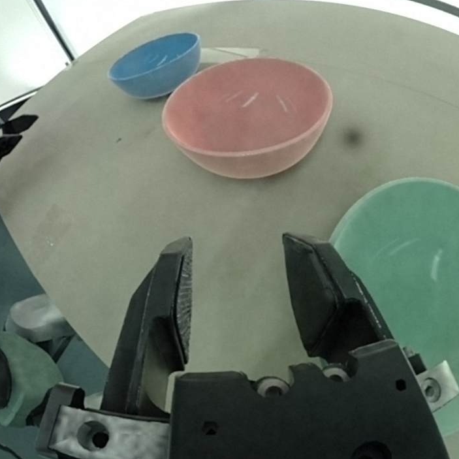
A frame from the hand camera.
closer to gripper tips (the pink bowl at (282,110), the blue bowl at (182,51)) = the pink bowl
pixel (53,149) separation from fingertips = 14.1 in
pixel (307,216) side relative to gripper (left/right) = right
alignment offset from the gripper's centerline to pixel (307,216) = right: 2.4 in, down: 0.9 in
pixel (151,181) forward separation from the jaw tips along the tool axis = 5.2 in
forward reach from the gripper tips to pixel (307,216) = 2.4 in
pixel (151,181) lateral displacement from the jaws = left: 2.6 in
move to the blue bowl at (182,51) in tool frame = left: 1.9 in, up: 4.7 in, forward: 12.3 in
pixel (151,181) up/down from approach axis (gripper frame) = down: 0.9 in
